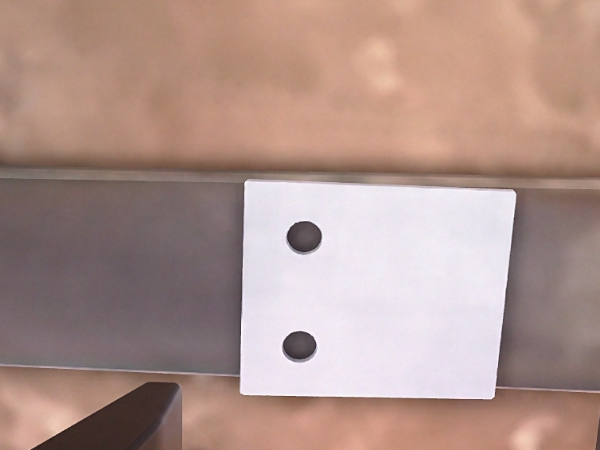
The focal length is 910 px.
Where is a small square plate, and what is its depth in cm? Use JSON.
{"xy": [399, 291], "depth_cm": 14.7}
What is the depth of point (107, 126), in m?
0.14
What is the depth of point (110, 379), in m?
0.15
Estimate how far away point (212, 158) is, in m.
0.14
